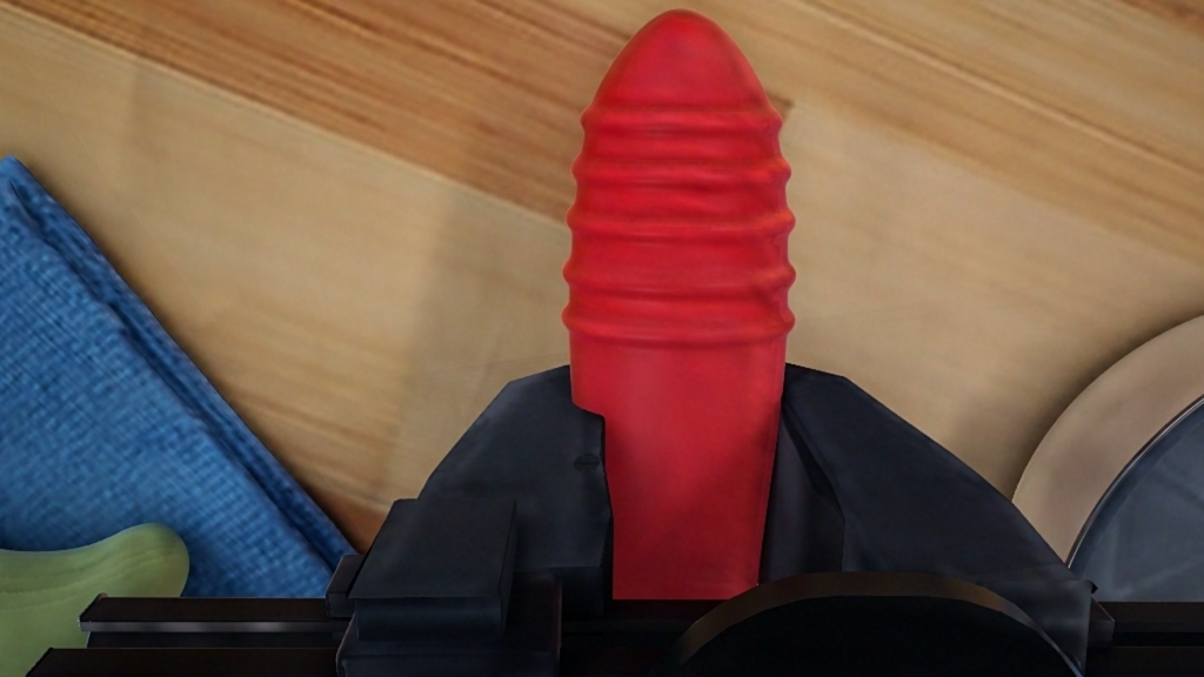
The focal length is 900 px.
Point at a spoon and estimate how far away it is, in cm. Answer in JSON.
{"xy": [690, 453], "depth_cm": 9.3}
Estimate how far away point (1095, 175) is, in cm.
14.2
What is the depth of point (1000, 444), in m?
0.155
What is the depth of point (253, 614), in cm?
7.2
